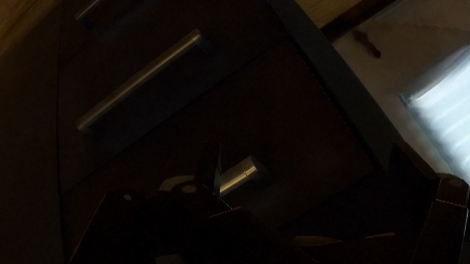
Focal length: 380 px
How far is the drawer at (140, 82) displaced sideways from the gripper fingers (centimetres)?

Left 13.2 centimetres.

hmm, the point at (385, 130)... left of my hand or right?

Right.

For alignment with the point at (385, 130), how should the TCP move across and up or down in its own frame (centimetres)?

Right 7.2 centimetres; down 2.2 centimetres.

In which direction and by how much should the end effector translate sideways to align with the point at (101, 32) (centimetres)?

Left 23.6 centimetres.

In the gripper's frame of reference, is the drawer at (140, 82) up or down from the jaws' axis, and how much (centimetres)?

Down 2.1 centimetres.

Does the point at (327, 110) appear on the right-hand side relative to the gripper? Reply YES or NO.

YES.

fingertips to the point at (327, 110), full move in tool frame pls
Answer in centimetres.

Right 3.8 centimetres; down 2.0 centimetres; forward 11.8 centimetres.

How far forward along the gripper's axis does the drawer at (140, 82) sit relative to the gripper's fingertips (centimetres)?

20.4 centimetres.

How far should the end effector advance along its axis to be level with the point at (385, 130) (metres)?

0.081 metres.

